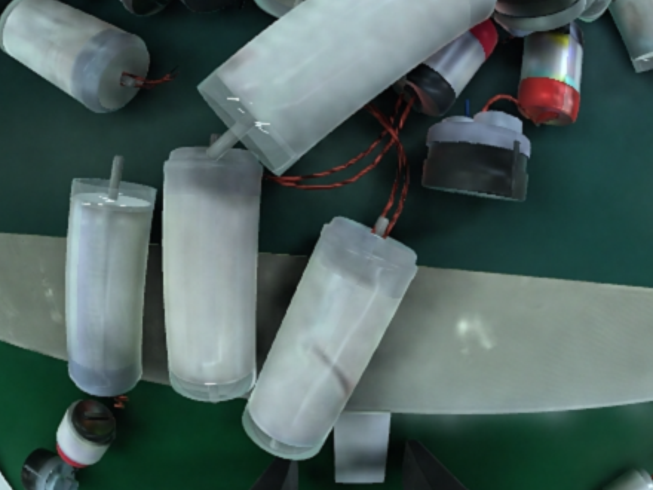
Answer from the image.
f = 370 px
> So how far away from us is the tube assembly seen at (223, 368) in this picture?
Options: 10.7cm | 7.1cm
7.1cm
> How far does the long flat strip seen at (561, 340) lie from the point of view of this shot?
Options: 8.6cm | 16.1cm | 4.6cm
8.6cm
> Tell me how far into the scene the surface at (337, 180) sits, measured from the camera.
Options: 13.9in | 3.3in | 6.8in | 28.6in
3.3in
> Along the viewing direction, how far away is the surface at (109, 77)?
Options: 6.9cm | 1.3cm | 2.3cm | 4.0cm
6.9cm
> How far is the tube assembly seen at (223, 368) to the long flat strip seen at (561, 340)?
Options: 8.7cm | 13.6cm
8.7cm
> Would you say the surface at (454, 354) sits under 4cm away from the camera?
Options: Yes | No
No
